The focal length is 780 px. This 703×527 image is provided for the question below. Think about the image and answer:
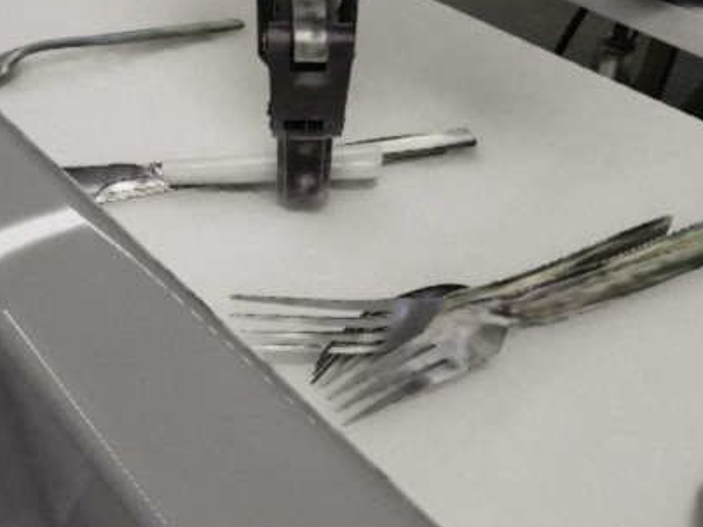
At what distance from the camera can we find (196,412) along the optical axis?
13.3 cm

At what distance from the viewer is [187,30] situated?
0.438 m

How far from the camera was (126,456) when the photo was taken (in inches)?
4.99

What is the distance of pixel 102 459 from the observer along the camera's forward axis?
128mm

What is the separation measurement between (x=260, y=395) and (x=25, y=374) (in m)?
0.044

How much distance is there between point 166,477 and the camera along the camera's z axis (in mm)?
124

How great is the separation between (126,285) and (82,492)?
40 millimetres

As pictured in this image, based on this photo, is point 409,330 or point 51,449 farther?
point 409,330

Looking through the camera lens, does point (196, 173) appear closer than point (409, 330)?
No

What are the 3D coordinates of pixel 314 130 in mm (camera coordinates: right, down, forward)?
(-13, -48, 276)

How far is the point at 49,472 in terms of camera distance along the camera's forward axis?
163 mm

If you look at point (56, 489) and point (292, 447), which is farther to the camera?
point (56, 489)

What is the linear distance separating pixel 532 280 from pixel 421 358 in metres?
0.055

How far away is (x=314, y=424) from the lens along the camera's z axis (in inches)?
5.25

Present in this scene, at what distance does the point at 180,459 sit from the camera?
126 millimetres

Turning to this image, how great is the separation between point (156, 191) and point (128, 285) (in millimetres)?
189

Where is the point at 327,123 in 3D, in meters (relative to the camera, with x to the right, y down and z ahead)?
(-0.009, -0.049, 0.271)
